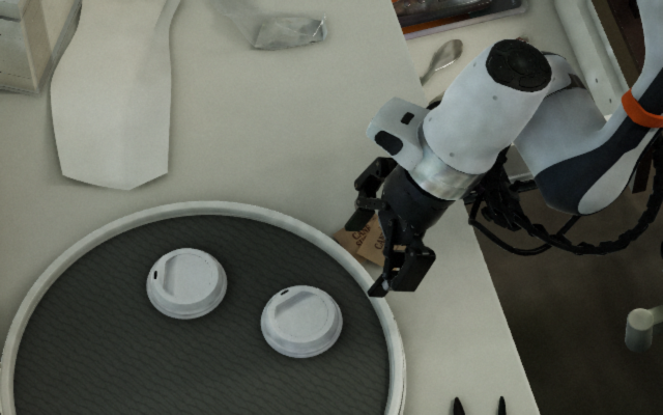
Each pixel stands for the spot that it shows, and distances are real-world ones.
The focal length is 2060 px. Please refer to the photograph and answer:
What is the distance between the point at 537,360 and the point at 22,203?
1145 millimetres

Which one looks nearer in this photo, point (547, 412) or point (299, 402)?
point (299, 402)

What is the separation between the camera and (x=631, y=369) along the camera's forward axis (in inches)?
131.06

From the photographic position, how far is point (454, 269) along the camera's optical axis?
7.925 ft

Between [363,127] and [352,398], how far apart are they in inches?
15.37

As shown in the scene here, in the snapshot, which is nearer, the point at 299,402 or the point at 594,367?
the point at 299,402

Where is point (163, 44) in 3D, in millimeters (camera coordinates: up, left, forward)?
(205, 212, 2596)

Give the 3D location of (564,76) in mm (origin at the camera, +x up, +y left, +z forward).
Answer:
(137, -243, 2155)

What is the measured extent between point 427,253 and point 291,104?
0.406m

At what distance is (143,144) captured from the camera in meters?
2.511

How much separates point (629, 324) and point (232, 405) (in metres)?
0.503

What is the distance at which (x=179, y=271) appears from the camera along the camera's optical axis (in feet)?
7.771

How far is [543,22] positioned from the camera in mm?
2812

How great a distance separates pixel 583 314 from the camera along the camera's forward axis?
3.387m

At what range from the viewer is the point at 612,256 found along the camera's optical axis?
3.448 metres

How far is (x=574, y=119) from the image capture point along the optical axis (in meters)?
2.138

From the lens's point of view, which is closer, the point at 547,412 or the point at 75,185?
the point at 75,185
